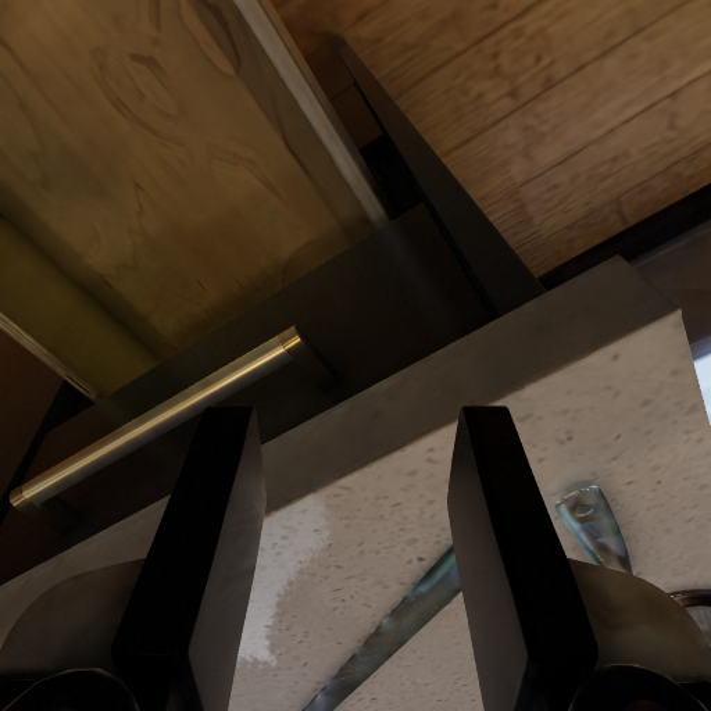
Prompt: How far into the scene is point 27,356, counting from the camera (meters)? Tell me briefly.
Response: In this image, the depth of point 27,356 is roughly 0.565 m.

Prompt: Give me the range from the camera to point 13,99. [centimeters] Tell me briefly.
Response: Point 13,99 lies at roughly 37.3 cm from the camera.

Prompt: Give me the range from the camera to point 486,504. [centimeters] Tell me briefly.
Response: Point 486,504 has a depth from the camera of 6.3 cm.

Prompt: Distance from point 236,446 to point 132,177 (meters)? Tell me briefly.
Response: Between point 132,177 and point 236,446, the distance is 0.401 m.

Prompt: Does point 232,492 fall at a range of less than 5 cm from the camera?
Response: Nope

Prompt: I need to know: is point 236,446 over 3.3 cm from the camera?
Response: Yep

